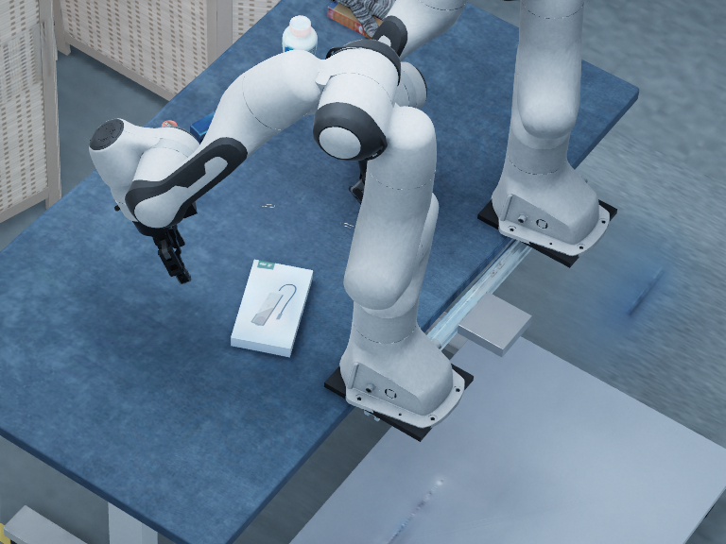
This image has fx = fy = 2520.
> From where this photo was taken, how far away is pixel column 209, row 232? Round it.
15 ft
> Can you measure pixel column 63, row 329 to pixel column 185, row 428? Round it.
1 ft
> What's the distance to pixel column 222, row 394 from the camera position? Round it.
14 ft
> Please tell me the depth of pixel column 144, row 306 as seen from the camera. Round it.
15 ft
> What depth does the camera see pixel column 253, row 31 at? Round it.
16 ft
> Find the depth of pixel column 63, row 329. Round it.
15 ft
